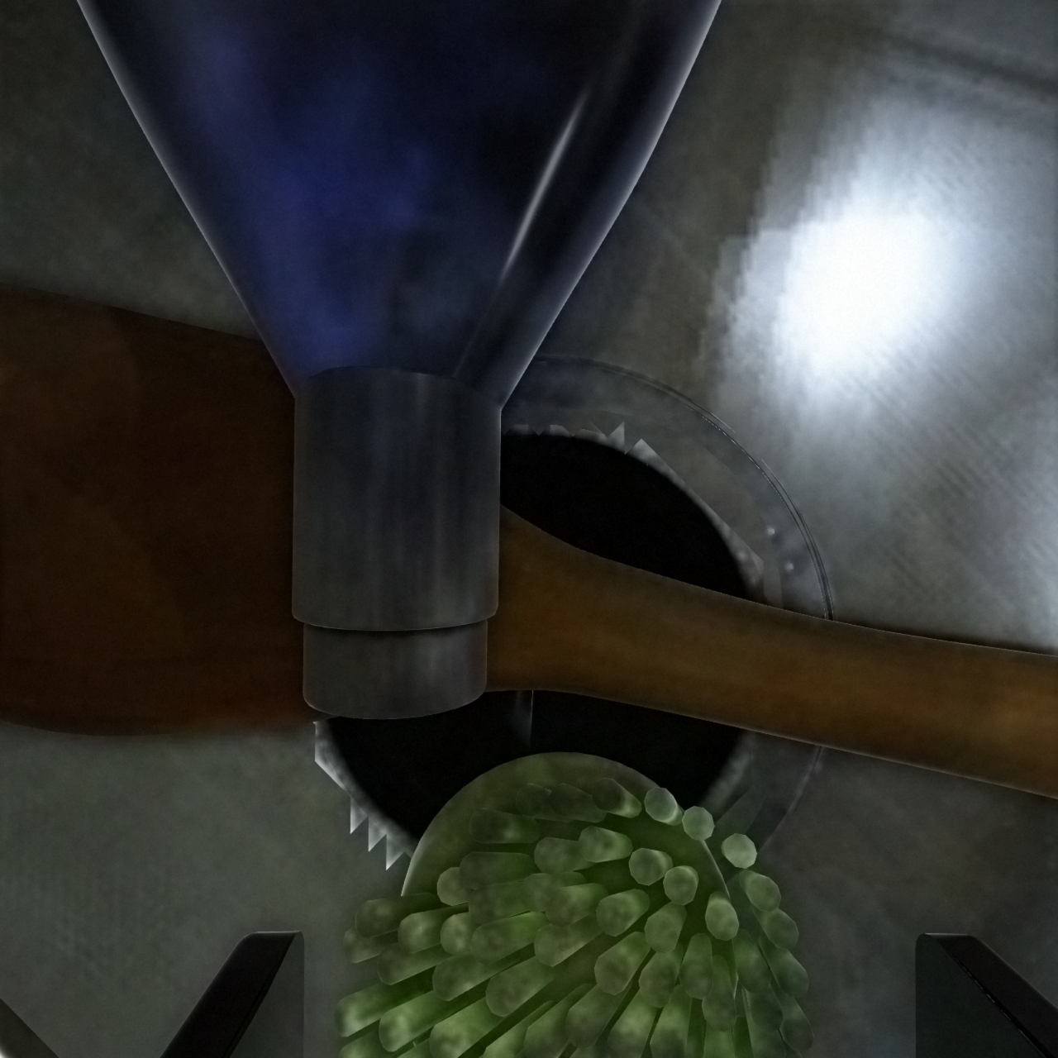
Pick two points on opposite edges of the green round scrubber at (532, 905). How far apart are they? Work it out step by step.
True size ≈ 5.5 cm
Edges: (362, 905), (779, 905)
Size in the image = 779 - 362 = 417 px
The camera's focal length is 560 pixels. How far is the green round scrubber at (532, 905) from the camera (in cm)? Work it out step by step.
Depth = focal length * true size / size in the image = 560 * 5.5 / 417 = 7.4 cm
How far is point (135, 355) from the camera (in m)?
0.10
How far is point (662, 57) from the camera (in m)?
0.07
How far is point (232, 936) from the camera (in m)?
0.10
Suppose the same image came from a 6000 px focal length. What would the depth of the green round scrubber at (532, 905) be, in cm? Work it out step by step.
Depth = focal length * true size / size in the image = 6000 * 5.5 / 417 = 79.1 cm
